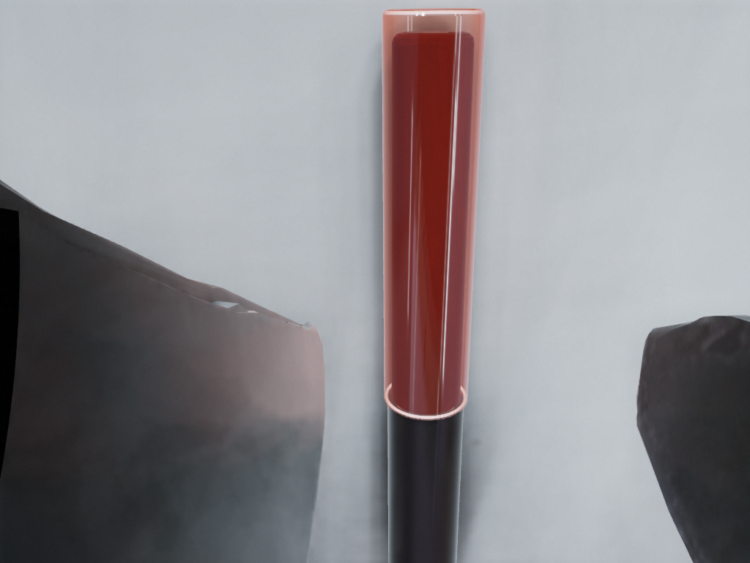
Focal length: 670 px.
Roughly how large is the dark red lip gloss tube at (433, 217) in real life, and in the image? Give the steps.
Actual size ≈ 6.4 cm
Opposite edges: (433, 8), (433, 420)
Size in pixels = 420 − 8 = 412 px
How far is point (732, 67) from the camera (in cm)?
10.9
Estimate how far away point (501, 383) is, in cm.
12.9
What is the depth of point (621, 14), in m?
0.105
